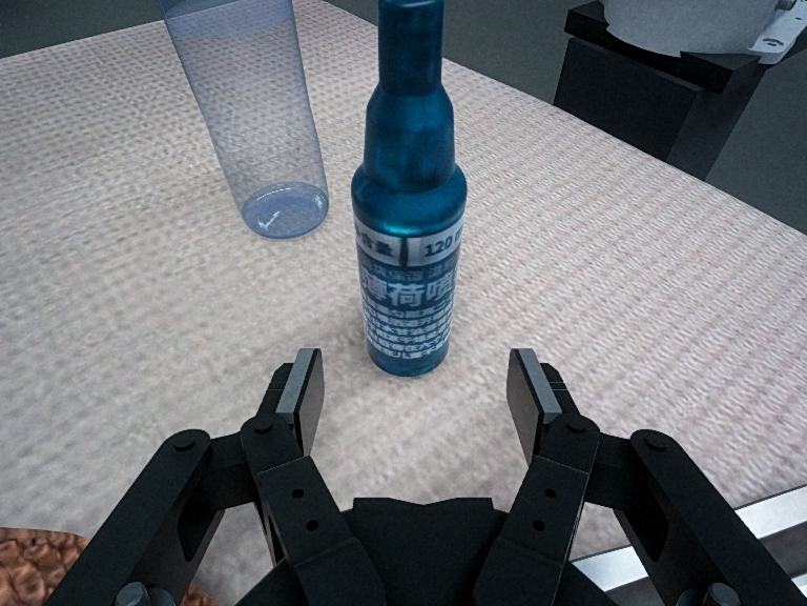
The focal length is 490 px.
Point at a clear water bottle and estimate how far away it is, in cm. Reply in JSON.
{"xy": [261, 78], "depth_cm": 21.2}
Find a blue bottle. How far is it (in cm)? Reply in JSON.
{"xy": [413, 264], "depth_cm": 16.9}
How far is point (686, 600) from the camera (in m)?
0.094
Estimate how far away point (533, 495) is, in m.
0.101
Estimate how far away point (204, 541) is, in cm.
12.0
